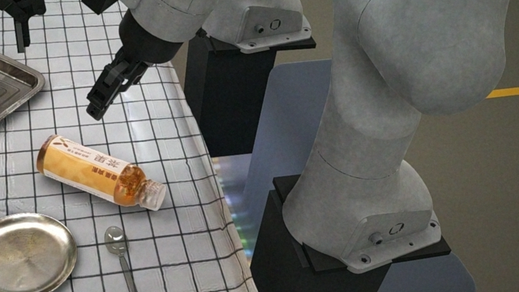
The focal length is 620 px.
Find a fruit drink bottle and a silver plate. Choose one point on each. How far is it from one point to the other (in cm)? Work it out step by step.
Fruit drink bottle: pixel (131, 181), depth: about 83.6 cm
Silver plate: pixel (21, 267), depth: about 78.3 cm
Difference across the image: about 17.0 cm
Depth difference = 83.6 - 78.3 = 5.3 cm
Straight-line distance = sqrt(difference across the image^2 + depth difference^2) = sqrt(17.0^2 + 5.3^2) = 17.8 cm
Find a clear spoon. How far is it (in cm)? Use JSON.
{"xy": [113, 241], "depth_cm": 82.7}
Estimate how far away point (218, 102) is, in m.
1.272
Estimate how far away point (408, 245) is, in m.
0.850
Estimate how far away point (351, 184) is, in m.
0.760
